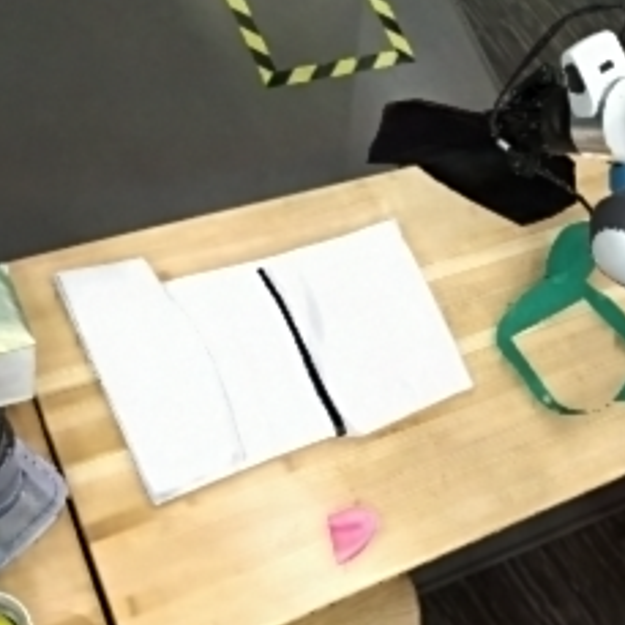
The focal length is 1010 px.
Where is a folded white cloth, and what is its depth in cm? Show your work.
Position in the image: (298, 342)
Opposite edges: (104, 389), (425, 281)
Span in the image = sqrt((425 - 104)^2 + (389 - 281)^2) = 339 px
Actual span: about 50.0 cm
Distance from the camera = focal length * actual span / span in the image = 1010 * 50.0 / 339 = 149.0 cm
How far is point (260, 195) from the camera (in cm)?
274.7
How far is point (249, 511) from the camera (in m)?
1.350
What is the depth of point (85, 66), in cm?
273.9
